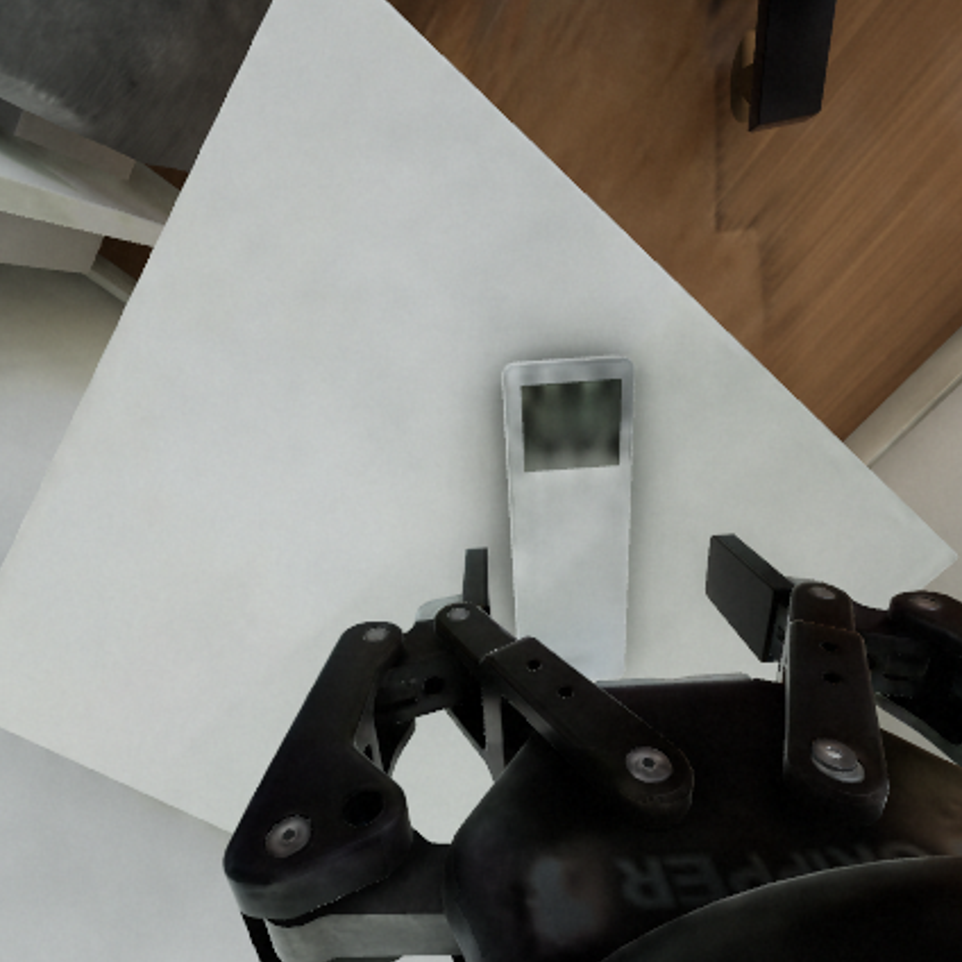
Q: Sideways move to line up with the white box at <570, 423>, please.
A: 8mm left
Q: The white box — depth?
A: 166mm
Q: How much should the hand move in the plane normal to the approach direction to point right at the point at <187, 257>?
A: 129mm left and 91mm up
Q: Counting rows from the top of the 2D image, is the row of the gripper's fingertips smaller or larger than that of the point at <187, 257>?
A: larger
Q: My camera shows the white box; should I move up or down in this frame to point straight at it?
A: up
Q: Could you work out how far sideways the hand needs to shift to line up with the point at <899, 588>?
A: 135mm right
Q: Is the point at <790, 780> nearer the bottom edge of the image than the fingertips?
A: yes
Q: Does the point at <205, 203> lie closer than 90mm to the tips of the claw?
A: no
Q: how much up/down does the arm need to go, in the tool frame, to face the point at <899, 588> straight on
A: 29mm down
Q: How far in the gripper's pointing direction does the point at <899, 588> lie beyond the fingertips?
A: 30mm
